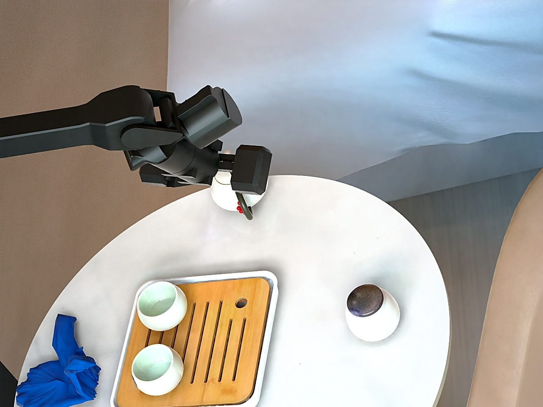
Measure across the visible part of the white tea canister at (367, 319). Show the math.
Real size ≈ 6.6 cm
Endpoints: (350, 329), (397, 304)
Apparent size = √((397 - 350)² + (329 - 304)²) = 53 px
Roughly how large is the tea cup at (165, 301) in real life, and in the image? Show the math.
Real size ≈ 6.6 cm
Endpoints: (143, 324), (179, 288)
Apparent size = √((179 - 143)² + (324 - 288)²) = 51 px
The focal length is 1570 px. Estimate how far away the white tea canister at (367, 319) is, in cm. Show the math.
Depth = focal length · real size / apparent size = 1570 · 6.6 / 53 = 195.5 cm
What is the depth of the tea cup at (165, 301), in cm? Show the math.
Depth = focal length · real size / apparent size = 1570 · 6.6 / 51 = 203.2 cm
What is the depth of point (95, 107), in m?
1.934
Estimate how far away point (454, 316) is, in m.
2.860
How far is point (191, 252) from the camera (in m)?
2.153
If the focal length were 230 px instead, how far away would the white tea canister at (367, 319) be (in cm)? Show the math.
Depth = focal length · real size / apparent size = 230 · 6.6 / 53 = 28.6 cm
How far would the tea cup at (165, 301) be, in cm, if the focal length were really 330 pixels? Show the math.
Depth = focal length · real size / apparent size = 330 · 6.6 / 51 = 42.7 cm
